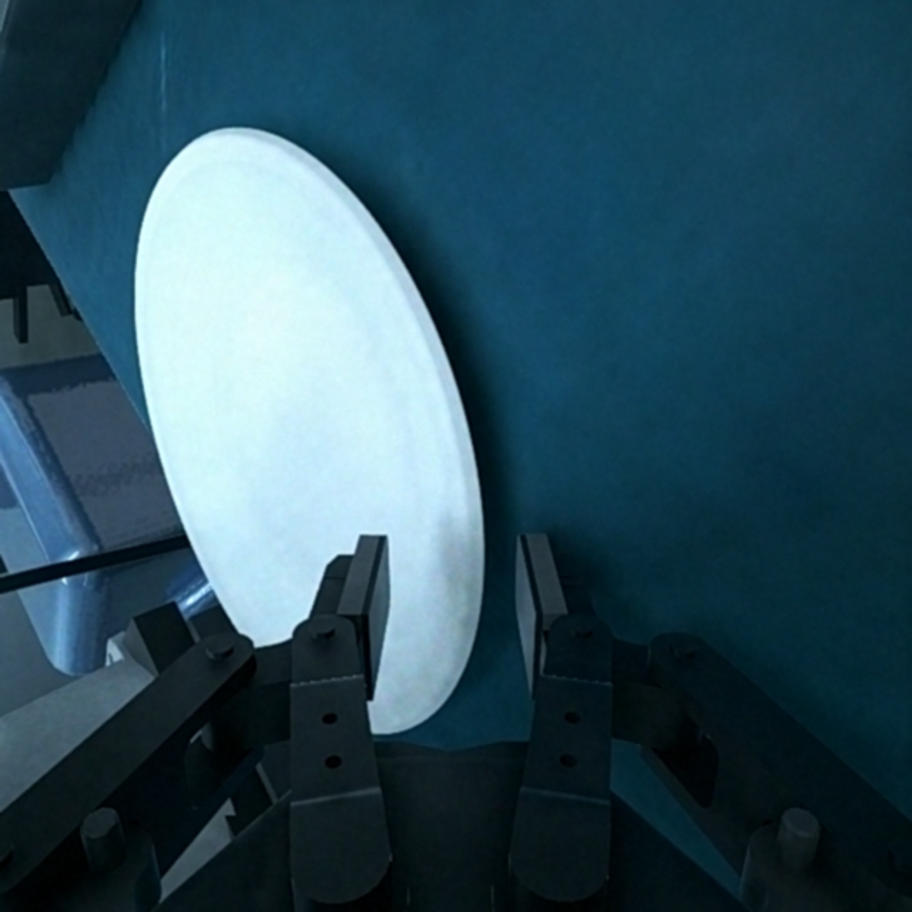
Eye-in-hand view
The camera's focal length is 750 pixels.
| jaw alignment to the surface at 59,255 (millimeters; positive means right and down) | -225, -40 |
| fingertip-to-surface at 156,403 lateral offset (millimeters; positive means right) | -130 |
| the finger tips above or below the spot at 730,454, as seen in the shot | below |
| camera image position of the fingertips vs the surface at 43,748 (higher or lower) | higher |
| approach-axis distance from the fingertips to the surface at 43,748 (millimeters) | 148 |
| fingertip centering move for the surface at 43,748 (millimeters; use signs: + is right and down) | -217, 196 |
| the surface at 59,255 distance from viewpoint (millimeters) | 429 |
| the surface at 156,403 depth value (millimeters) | 328 |
